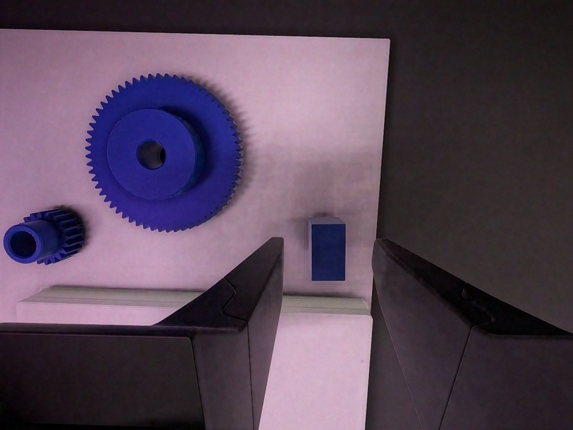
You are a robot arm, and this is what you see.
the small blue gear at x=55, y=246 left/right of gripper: left
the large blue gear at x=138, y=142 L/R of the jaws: left
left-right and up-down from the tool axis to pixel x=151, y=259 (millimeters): left 76, down 21
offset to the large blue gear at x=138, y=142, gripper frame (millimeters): left 69, up 32, forward 22
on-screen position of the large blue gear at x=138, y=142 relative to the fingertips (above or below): above
